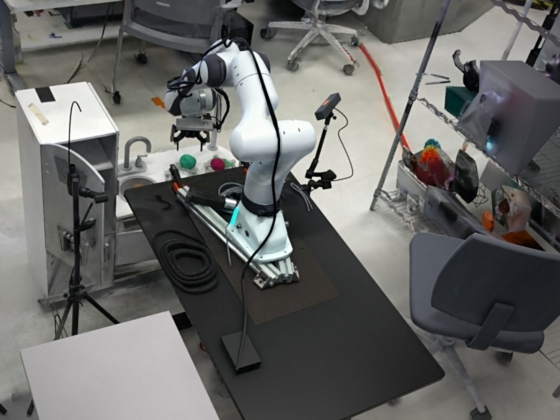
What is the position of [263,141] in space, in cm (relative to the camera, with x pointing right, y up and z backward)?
(-4.6, 18.6, -193.2)

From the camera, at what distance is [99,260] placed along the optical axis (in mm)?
2364

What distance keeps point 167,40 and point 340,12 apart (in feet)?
3.836

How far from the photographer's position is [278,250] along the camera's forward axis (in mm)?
2140

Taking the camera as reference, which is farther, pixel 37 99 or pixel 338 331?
pixel 37 99

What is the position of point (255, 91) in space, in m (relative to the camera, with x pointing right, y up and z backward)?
(-0.070, 0.334, -2.005)

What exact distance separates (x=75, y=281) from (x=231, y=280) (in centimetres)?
56.2

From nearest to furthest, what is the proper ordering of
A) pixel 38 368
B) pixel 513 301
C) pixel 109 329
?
pixel 38 368, pixel 109 329, pixel 513 301

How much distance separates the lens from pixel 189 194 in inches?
87.66

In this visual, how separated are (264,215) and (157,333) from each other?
45.8 cm

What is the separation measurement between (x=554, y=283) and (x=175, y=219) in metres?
1.196

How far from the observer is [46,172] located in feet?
7.437

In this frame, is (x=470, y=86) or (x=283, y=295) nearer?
(x=283, y=295)

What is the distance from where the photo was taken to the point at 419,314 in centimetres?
246.3

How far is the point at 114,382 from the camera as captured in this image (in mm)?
1869

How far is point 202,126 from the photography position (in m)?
2.608

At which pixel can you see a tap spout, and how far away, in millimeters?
[136, 139], 2673 millimeters

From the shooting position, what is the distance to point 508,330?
238.2 cm
